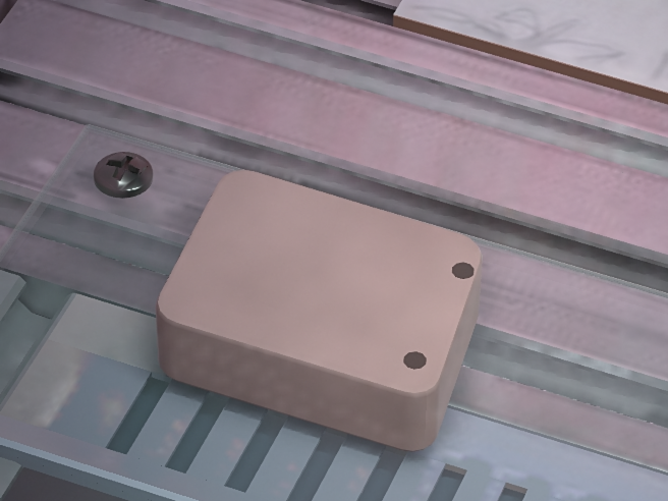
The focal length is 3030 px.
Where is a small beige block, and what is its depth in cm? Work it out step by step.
Location: (340, 359)
Endpoints: (176, 263), (465, 352)
Span in pixels = √((465 - 176)² + (352 - 263)²) = 302 px
True span ≈ 5.2 cm
Depth = focal length × true span / span in pixels = 3030 × 5.2 / 302 = 52.2 cm
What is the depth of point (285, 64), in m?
0.604
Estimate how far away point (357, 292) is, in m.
0.519
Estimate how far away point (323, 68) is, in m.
0.602
